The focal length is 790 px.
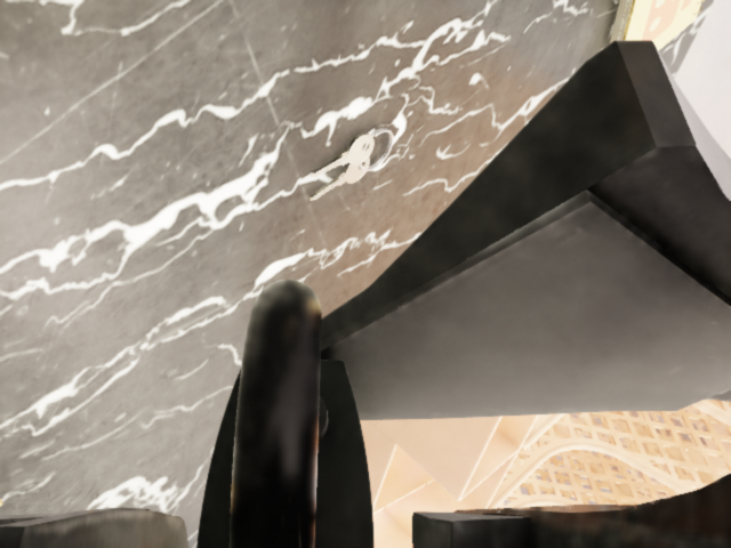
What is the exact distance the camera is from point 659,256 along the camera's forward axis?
0.105 m

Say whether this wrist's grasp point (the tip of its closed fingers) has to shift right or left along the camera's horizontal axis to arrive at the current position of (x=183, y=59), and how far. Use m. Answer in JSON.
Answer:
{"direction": "left", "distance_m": 0.046}

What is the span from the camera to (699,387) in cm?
13.2

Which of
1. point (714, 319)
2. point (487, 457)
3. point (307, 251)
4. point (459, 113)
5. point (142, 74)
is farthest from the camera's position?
point (487, 457)

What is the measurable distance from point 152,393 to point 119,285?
70 millimetres

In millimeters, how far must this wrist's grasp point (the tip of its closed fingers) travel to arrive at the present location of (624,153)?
54

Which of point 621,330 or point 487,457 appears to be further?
point 487,457

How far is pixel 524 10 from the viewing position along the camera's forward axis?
34.6cm

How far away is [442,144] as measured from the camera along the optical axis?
36.7 centimetres

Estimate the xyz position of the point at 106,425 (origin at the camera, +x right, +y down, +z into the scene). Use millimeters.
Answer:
(-102, 59, 310)

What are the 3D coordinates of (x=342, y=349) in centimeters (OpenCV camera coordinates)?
(-0.4, 1.2, 12.0)

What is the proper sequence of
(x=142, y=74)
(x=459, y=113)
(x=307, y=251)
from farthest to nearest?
1. (x=459, y=113)
2. (x=307, y=251)
3. (x=142, y=74)

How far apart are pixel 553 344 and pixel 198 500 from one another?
0.333 meters

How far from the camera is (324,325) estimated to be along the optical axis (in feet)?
0.402

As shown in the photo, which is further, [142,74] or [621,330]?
[142,74]

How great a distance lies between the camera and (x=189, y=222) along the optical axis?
0.270 metres

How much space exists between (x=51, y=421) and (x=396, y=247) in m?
0.185

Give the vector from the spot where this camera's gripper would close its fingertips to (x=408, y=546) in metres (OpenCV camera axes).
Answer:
(0.038, 0.183, 0.508)

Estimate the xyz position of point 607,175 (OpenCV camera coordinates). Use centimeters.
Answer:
(3.0, -1.2, 9.7)

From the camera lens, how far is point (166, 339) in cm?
30.3

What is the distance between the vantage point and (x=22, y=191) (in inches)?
8.38

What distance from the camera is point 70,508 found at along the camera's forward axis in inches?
12.90

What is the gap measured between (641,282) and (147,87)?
0.525 ft

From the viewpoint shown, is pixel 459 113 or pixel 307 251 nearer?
pixel 307 251

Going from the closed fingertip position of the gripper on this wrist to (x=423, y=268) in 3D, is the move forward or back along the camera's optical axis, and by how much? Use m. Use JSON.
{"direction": "forward", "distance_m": 0.029}

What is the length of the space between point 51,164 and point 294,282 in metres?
0.158

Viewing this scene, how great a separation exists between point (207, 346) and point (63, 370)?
68mm
